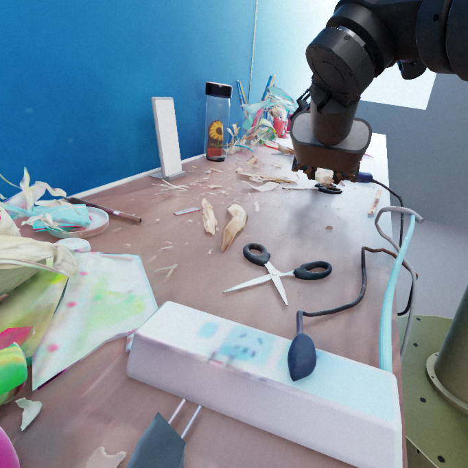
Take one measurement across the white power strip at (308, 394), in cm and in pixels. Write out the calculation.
Actual span ≈ 18.4 cm
Opposite edges: (140, 327), (402, 431)
Span in the image = √((402 − 140)² + (431 − 327)²) = 282 px
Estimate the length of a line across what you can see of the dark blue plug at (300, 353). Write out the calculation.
Actual span ≈ 2.9 cm
Opposite edges: (297, 334), (305, 377)
Span in the image = √((305 − 297)² + (377 − 334)²) = 44 px
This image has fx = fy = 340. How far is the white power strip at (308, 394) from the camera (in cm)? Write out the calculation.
Depth = focal length × actual span / span in the image = 340 × 18.4 / 282 = 22.2 cm
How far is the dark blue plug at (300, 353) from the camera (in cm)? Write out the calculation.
Depth = focal length × actual span / span in the image = 340 × 2.9 / 44 = 22.4 cm
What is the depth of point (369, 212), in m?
0.660
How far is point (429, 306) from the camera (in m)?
1.777
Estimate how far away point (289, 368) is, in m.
0.222
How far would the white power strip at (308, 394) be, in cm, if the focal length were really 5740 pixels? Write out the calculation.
Depth = focal length × actual span / span in the image = 5740 × 18.4 / 282 = 374.5 cm
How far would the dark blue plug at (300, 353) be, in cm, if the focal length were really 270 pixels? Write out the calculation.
Depth = focal length × actual span / span in the image = 270 × 2.9 / 44 = 17.8 cm
